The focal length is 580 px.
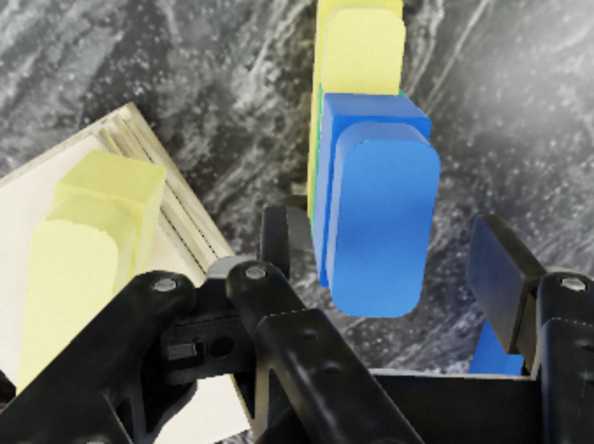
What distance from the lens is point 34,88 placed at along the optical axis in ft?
0.898

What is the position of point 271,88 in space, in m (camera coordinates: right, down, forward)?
(-0.013, -0.064, 0.275)

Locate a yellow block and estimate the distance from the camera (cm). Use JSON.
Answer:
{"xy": [354, 55], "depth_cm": 21.1}

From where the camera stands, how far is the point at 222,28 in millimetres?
263

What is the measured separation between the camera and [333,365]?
0.293 ft

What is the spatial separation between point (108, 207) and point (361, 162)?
8.5cm

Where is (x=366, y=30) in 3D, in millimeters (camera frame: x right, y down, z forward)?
(25, -69, 208)

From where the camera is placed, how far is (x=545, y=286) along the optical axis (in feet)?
0.404

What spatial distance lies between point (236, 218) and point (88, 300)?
0.414ft

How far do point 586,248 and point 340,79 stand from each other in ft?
0.584

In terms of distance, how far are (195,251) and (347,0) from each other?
13.0cm

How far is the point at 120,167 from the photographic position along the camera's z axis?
21.6cm

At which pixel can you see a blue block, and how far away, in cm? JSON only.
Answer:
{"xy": [362, 236], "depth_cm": 17.9}

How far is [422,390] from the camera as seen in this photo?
9.5cm

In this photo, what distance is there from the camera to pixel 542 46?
268 millimetres

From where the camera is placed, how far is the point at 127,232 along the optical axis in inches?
7.40
